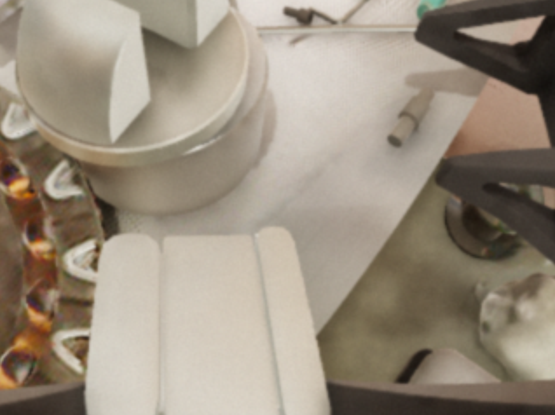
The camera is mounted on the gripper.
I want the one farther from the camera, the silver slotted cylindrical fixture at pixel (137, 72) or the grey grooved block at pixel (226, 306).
the silver slotted cylindrical fixture

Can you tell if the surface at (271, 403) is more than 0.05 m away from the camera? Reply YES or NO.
YES

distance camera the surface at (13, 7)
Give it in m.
0.232 m

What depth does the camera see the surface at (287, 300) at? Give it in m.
0.097 m

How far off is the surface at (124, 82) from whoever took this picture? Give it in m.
0.149 m

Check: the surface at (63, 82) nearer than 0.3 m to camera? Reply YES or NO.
YES

